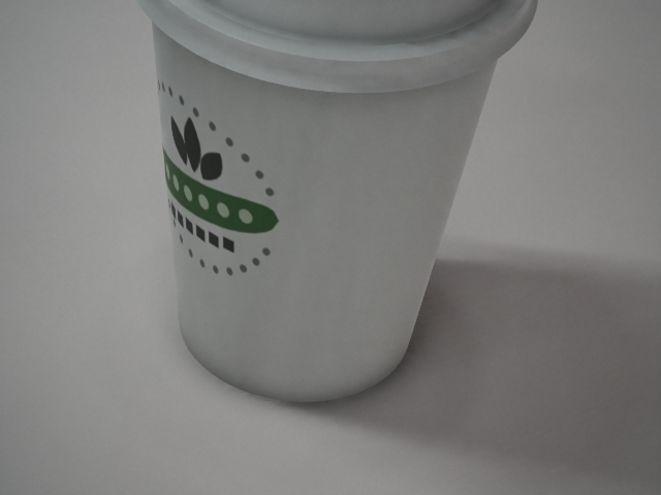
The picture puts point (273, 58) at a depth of 50.7 cm.
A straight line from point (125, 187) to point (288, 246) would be 11.0 cm long.
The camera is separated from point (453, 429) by 58.7 cm.
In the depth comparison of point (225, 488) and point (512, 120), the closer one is point (225, 488).
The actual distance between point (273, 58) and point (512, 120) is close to 19.3 cm.
